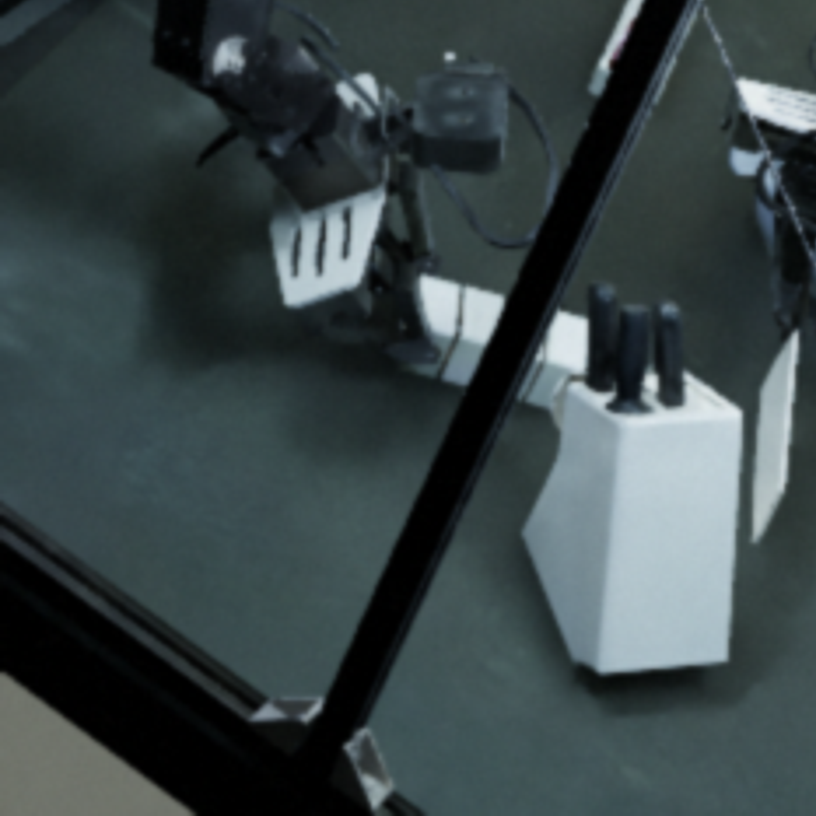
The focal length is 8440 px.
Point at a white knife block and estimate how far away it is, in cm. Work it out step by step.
Pixel: (656, 548)
Endpoints: (620, 672), (636, 417)
Apparent size = √((636 − 620)² + (672 − 417)²) = 256 px
Physical size ≈ 13.6 cm
Depth = focal length × physical size ÷ apparent size = 8440 × 13.6 ÷ 256 = 448.4 cm
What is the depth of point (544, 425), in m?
4.410
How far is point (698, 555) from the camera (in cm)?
428.4
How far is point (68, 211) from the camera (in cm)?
439.6
